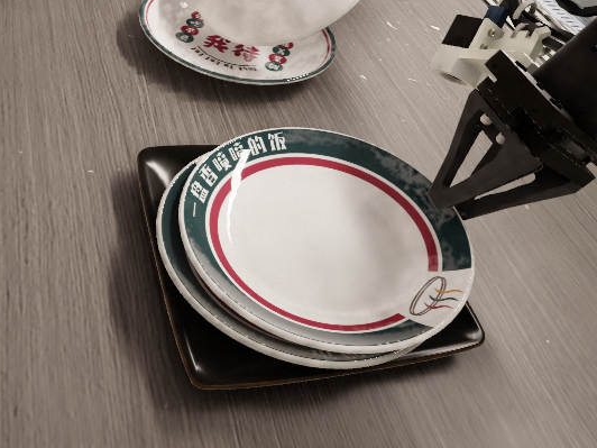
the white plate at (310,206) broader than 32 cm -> no
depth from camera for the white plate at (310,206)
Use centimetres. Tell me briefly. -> I'd estimate 46.8 cm.
